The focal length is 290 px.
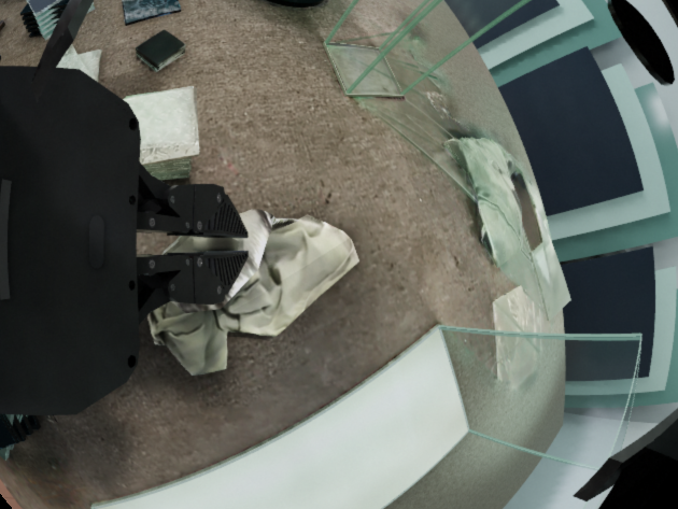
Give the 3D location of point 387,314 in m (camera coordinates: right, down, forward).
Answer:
(0.067, 0.082, 0.382)

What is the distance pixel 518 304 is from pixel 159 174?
674 mm

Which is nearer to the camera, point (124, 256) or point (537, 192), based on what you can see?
point (124, 256)

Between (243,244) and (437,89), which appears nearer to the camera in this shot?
(243,244)

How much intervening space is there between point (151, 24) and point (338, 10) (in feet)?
1.136

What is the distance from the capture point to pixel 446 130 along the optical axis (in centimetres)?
49.0

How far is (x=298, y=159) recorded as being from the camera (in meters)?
0.344

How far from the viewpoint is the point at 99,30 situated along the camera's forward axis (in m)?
0.214

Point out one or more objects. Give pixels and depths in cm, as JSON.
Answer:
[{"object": "tall clear glass vessel", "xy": [425, 12], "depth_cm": 22.0}, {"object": "single dark glass tile", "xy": [158, 0], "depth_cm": 25.1}]

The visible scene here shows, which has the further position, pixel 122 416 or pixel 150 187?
pixel 122 416

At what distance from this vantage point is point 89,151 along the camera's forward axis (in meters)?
0.047

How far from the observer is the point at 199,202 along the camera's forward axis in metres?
0.131

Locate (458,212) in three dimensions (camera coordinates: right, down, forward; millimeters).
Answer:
(213, -72, 475)

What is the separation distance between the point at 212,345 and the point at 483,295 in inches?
18.08

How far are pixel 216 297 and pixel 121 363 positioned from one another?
0.310 ft

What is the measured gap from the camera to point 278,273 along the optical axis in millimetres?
279

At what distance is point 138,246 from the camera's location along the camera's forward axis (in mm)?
249

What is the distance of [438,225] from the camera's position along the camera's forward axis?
1.461 feet
